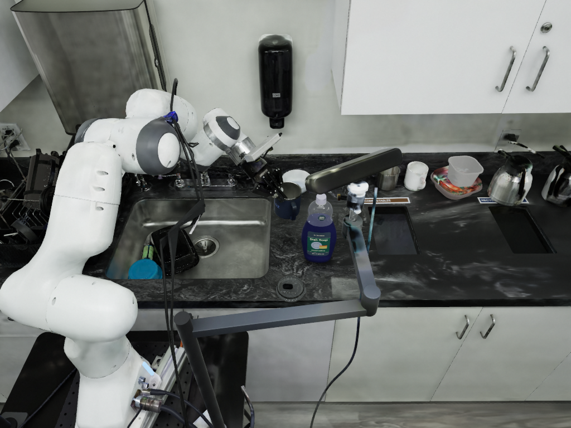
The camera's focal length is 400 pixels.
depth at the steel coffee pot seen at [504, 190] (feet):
4.8
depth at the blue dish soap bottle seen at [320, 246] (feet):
4.1
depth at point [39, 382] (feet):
3.5
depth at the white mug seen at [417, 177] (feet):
5.0
